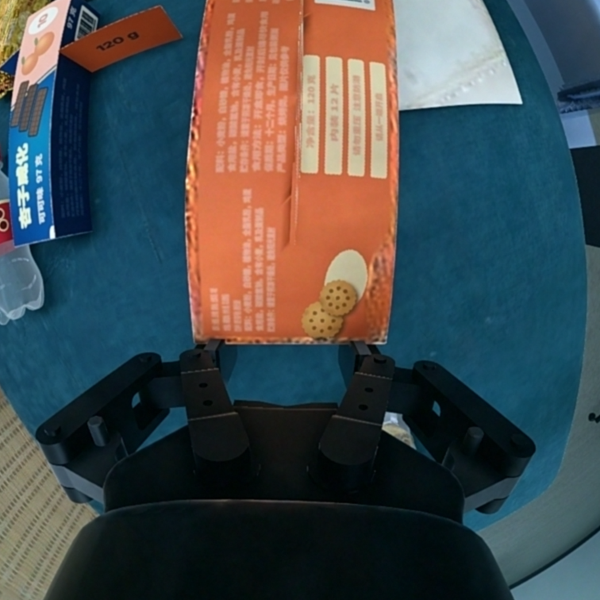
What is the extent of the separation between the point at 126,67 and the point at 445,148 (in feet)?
0.854

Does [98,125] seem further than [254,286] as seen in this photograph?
Yes

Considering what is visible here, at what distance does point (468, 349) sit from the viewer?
0.243 m

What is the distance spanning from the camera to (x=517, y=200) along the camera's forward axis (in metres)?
0.206

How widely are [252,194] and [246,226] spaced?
1.3 cm

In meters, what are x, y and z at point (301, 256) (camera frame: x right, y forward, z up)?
(0.001, 0.121, 0.017)

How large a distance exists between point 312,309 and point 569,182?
0.948 ft

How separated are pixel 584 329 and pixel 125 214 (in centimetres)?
47.3

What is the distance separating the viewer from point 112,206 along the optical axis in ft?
0.660

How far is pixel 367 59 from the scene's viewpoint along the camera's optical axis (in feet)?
0.327

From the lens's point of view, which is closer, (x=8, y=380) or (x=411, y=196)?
(x=411, y=196)

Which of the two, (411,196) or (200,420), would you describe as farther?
(411,196)

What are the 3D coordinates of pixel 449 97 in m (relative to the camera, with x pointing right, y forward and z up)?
(0.114, 0.179, 0.155)

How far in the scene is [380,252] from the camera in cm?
12.1

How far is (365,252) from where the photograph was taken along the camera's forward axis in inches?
4.77

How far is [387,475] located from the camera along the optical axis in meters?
0.058

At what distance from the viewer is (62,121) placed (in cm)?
14.7
